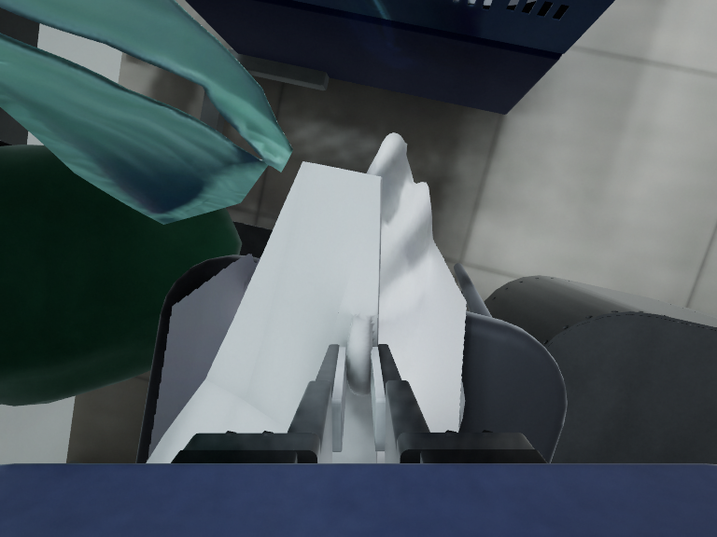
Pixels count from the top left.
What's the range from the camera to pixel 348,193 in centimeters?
18.1cm

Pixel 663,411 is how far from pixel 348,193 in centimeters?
44.4cm

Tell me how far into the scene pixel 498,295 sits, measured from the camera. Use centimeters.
66.4cm

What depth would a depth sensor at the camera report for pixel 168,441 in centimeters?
21.8cm

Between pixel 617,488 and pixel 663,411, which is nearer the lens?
pixel 617,488

